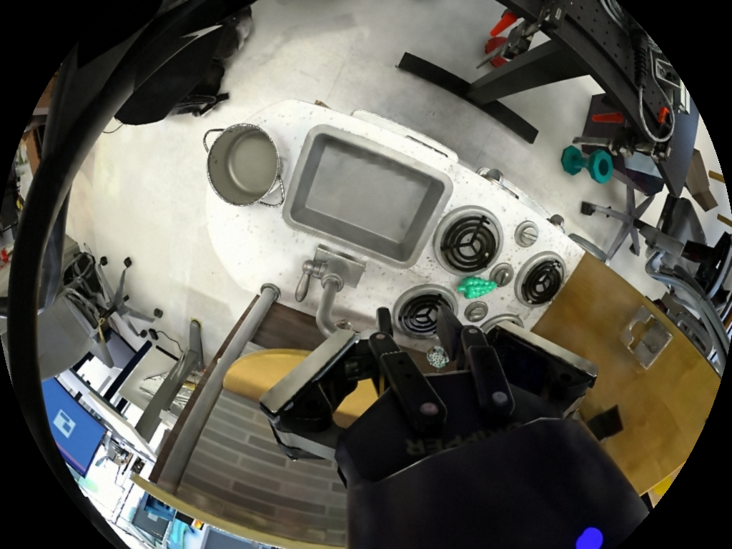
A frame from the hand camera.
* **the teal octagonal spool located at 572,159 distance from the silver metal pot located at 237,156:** 121 centimeters
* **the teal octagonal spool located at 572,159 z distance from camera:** 76 centimeters
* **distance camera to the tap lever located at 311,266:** 41 centimeters
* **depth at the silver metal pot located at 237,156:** 37 centimeters
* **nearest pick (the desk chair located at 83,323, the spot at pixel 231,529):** the spot at pixel 231,529
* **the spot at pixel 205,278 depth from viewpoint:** 117 centimeters
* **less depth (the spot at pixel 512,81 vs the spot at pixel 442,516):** the spot at pixel 442,516
